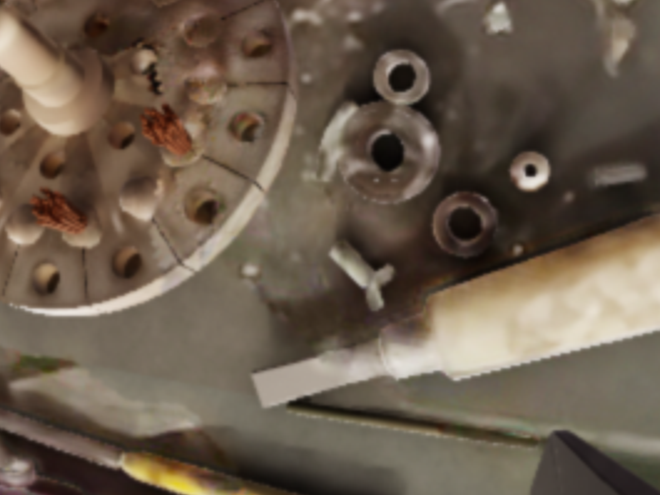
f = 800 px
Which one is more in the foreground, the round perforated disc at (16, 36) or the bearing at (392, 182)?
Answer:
The round perforated disc
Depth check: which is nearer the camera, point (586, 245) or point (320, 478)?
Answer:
Point (586, 245)
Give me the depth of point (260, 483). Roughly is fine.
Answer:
27 centimetres
